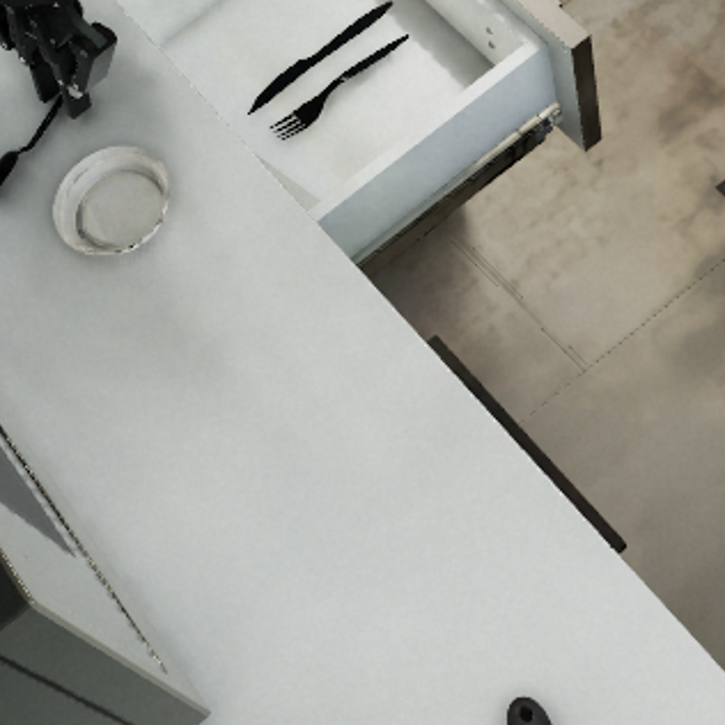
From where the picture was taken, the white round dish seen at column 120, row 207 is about one hundred ten centimetres away.
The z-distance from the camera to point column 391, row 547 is ninety-five centimetres.
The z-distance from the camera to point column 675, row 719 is eighty-seven centimetres.
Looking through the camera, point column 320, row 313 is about one hundred three centimetres away.
